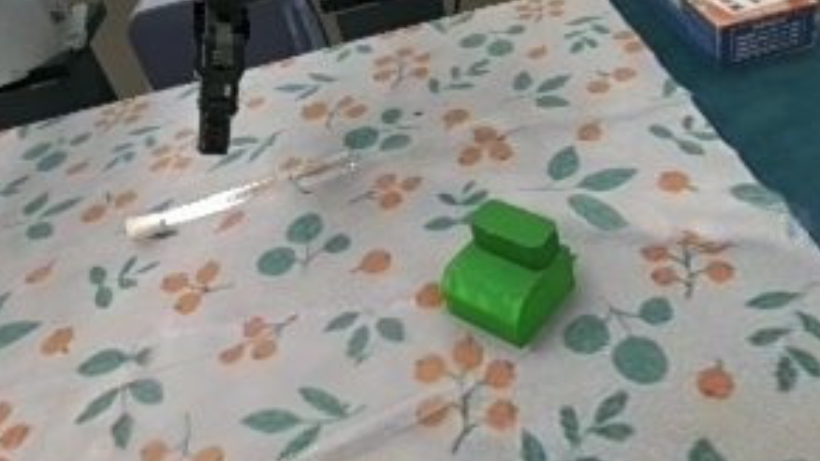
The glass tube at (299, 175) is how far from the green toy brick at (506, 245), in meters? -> 0.246 m
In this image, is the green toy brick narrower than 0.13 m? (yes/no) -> Yes
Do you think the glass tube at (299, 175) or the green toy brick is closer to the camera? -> The green toy brick
